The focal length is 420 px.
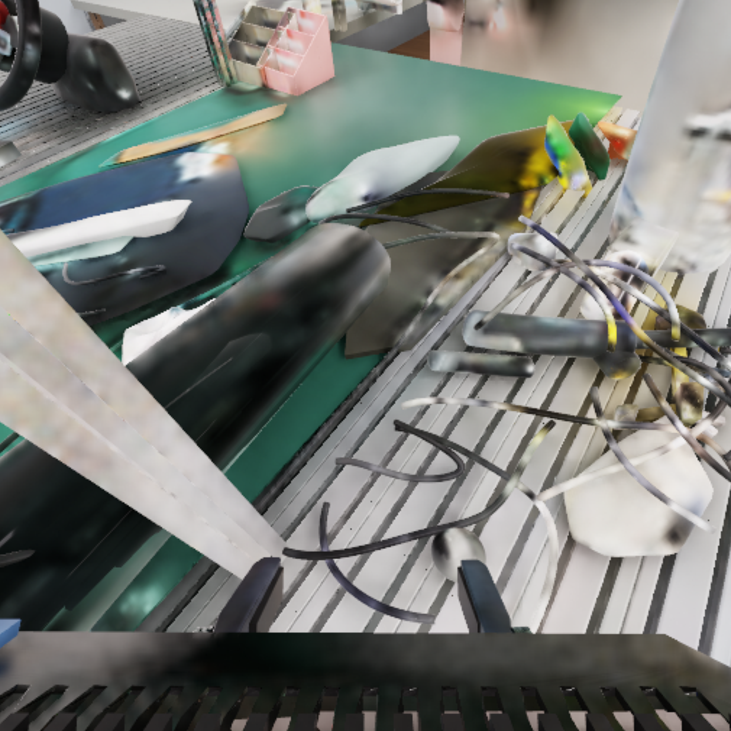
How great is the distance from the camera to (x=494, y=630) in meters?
0.130

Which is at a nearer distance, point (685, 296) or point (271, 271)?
point (271, 271)

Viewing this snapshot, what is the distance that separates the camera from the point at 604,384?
35.3cm

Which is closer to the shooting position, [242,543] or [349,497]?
[242,543]

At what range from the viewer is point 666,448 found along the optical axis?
0.923ft

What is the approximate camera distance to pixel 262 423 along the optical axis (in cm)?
31.7

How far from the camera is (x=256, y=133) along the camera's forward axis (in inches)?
26.45

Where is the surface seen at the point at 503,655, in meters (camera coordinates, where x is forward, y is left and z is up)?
(0.040, -0.012, -0.024)

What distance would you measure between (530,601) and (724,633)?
0.355 feet

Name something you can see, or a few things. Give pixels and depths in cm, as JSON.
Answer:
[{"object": "steering wheel", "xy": [83, 83], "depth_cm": 74.4}, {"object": "long tan strip", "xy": [154, 149], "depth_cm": 65.4}]

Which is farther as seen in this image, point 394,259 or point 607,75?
point 607,75

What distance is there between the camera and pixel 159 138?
69.4cm

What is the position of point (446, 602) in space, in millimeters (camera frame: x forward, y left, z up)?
(283, -52, -144)

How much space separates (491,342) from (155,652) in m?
0.351

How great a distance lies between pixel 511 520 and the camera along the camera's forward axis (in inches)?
11.97

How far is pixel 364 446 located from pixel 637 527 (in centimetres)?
19.1

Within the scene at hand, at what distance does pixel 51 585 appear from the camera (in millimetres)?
228

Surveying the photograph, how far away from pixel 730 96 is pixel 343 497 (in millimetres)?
420
